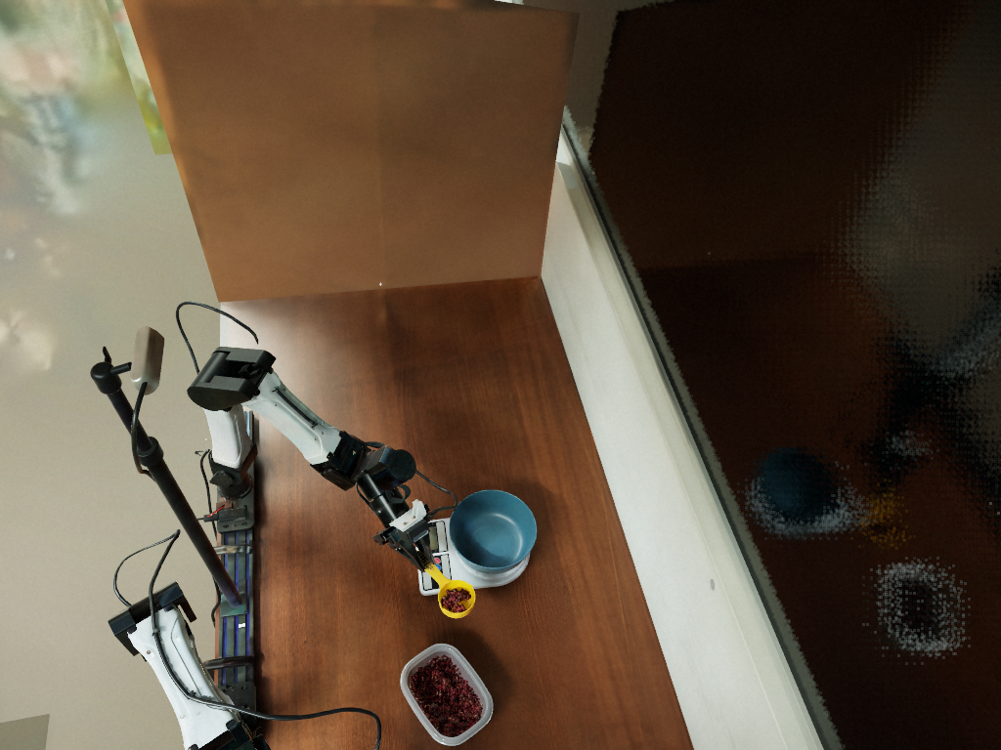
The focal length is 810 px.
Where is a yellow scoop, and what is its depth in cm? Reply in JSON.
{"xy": [445, 586], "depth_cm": 142.0}
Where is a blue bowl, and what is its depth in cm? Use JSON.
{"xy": [509, 522], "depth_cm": 161.2}
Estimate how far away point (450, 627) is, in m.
1.514
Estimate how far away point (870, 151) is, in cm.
81.9
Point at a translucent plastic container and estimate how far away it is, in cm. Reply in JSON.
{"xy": [461, 661], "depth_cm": 140.3}
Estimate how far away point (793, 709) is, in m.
1.096
